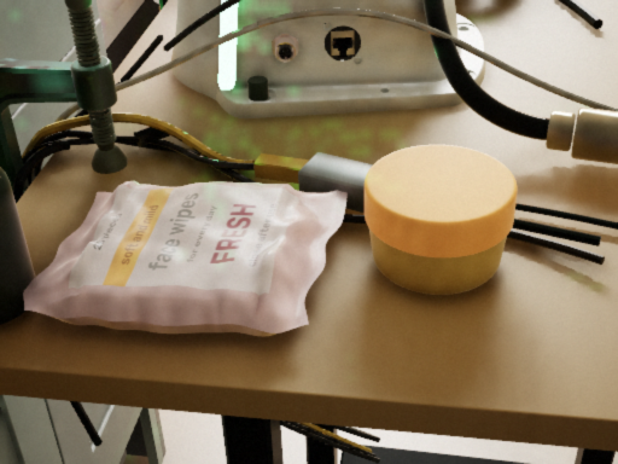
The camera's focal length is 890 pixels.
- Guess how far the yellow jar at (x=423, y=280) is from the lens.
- 414 millimeters
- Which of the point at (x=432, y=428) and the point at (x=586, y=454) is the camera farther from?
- The point at (x=586, y=454)
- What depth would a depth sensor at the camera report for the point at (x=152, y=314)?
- 393 millimeters
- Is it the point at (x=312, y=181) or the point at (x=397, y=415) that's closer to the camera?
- The point at (x=397, y=415)
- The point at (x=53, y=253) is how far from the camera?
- 461 millimeters
